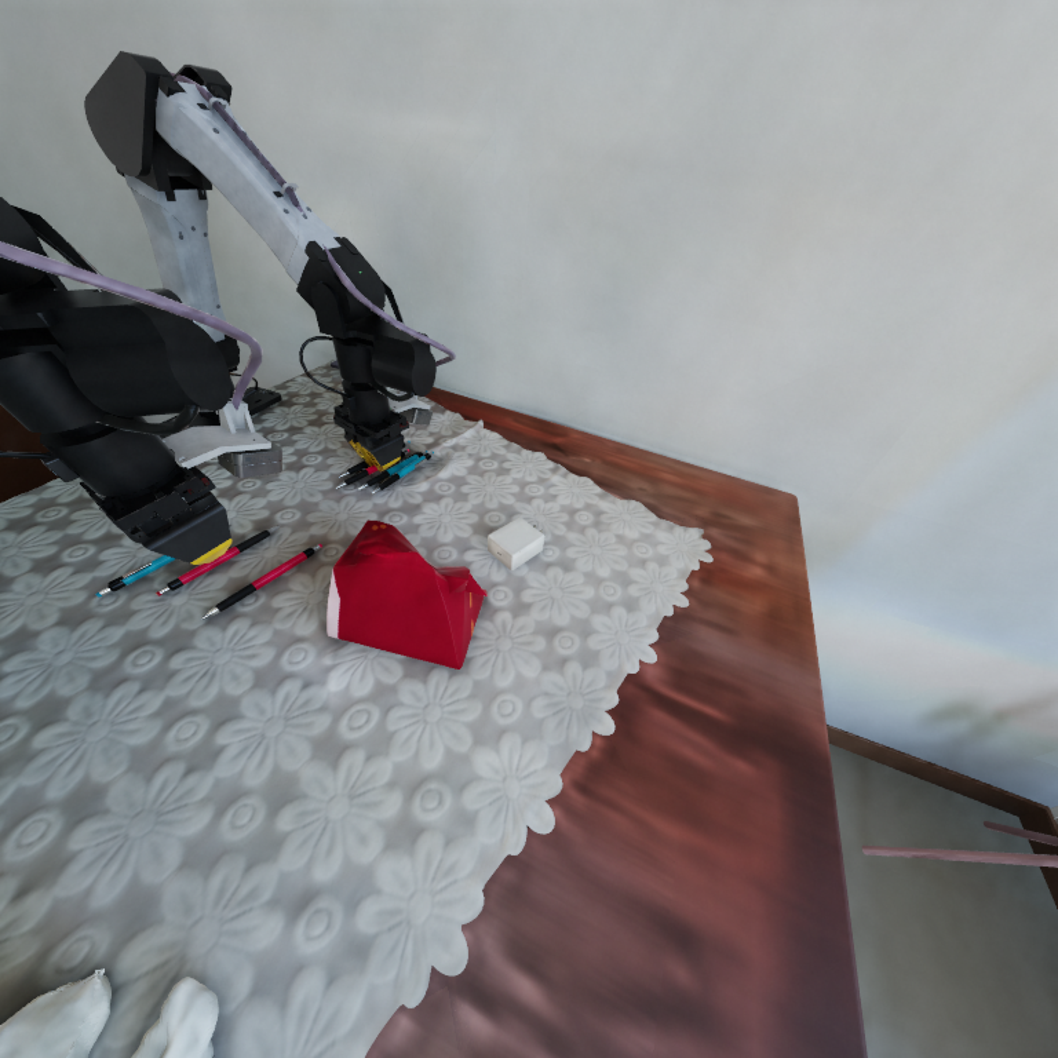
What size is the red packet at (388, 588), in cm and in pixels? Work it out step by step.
True size ≈ 16.0 cm
Edges: (332, 572), (478, 614)
Size in pixels = √((478 − 332)² + (614 − 572)²) = 152 px
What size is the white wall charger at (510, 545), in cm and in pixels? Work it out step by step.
True size ≈ 6.6 cm
Edges: (495, 556), (536, 529)
Size in pixels = √((536 − 495)² + (556 − 529)²) = 49 px
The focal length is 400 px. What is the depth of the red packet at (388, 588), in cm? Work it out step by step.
Distance from the camera = focal length × true size ÷ size in pixels = 400 × 16.0 ÷ 152 = 42.1 cm
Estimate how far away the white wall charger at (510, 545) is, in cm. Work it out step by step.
Distance from the camera = focal length × true size ÷ size in pixels = 400 × 6.6 ÷ 49 = 53.9 cm
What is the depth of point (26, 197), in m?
1.011
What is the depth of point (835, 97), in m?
0.451
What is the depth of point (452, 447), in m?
0.717
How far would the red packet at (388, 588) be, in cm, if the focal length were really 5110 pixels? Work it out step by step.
Distance from the camera = focal length × true size ÷ size in pixels = 5110 × 16.0 ÷ 152 = 537.9 cm
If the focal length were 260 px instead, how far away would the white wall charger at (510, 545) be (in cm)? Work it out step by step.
Distance from the camera = focal length × true size ÷ size in pixels = 260 × 6.6 ÷ 49 = 35.0 cm
